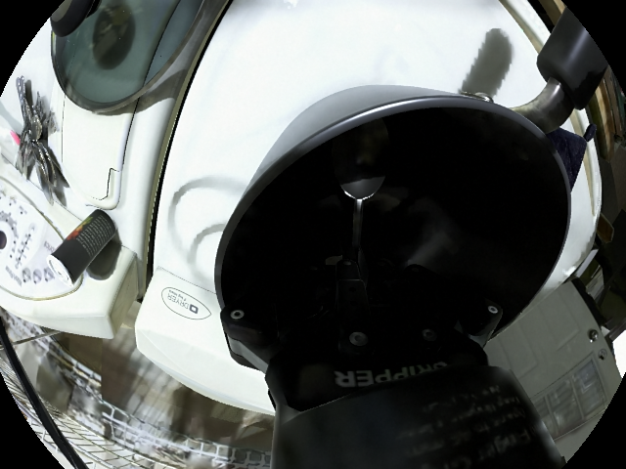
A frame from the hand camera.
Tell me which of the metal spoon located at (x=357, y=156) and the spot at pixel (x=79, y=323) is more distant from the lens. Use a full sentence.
Of the metal spoon located at (x=357, y=156) and the spot at pixel (x=79, y=323), the one farther from the camera is the spot at pixel (x=79, y=323).

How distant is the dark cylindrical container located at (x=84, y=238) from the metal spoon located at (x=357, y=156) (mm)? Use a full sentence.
The straight-line distance between the metal spoon located at (x=357, y=156) and the dark cylindrical container located at (x=84, y=238) is 272 millimeters.

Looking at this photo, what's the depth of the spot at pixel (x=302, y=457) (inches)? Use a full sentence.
The depth of the spot at pixel (x=302, y=457) is 1.2 inches.

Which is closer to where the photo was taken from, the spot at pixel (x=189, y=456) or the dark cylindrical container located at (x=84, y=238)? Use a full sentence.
Between the dark cylindrical container located at (x=84, y=238) and the spot at pixel (x=189, y=456), the nearer to the camera turns out to be the dark cylindrical container located at (x=84, y=238).

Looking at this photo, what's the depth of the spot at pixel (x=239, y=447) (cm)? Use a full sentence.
Measured from the camera, the spot at pixel (x=239, y=447) is 41.7 centimeters away.

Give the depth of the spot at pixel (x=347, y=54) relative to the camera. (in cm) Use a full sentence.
The camera sees the spot at pixel (x=347, y=54) at a depth of 12.3 centimeters.

